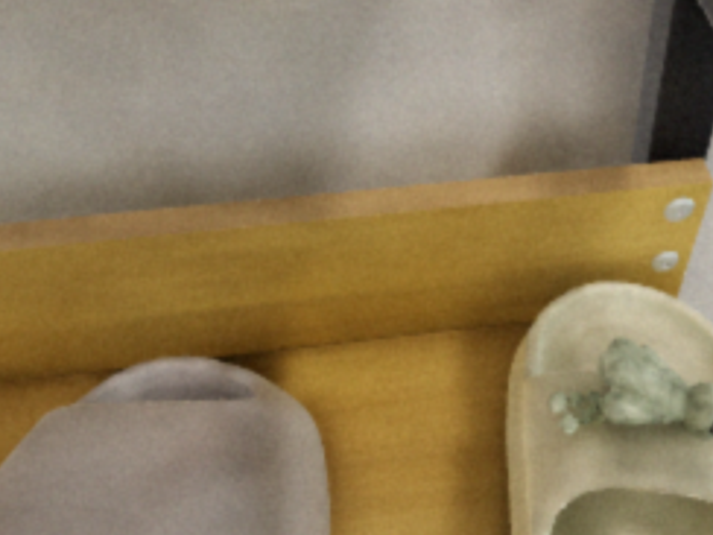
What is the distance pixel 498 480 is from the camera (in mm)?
222

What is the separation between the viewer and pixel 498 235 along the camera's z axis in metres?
0.23

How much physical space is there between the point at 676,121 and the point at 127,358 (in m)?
0.26

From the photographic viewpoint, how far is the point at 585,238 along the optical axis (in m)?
0.23

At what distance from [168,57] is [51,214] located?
109 mm

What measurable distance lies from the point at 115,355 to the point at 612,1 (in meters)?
0.26

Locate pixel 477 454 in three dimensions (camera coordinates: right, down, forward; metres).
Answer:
(0.053, 0.079, 0.233)

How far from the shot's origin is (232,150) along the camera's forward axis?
29.3cm

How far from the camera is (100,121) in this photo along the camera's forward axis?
0.954 feet

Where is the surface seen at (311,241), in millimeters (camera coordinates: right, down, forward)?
(-10, -8, 245)

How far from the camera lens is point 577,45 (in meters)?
0.23

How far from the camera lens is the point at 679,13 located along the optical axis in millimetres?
183

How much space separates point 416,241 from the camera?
9.47 inches

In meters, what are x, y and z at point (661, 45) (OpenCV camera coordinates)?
(0.110, -0.079, 0.197)

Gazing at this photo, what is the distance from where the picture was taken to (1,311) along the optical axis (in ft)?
0.94
